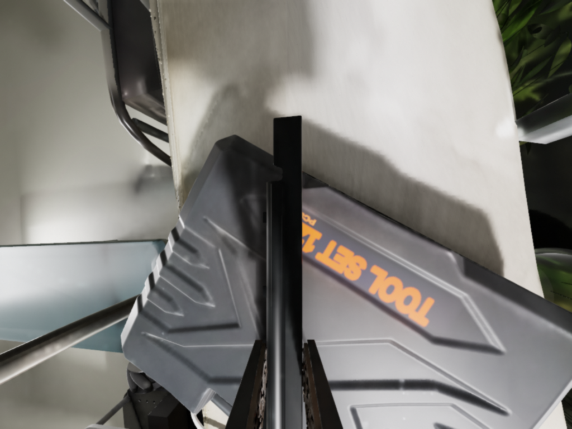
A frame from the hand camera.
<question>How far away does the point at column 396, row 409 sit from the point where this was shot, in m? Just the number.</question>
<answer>0.142</answer>
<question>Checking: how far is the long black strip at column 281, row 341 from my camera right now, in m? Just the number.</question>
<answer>0.107</answer>
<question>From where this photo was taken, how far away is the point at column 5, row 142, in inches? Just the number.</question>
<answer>44.3</answer>
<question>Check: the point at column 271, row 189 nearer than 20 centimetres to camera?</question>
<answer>yes</answer>
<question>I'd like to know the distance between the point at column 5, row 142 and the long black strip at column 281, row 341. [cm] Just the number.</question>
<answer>193.7</answer>
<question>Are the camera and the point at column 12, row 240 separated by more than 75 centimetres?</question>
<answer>yes</answer>
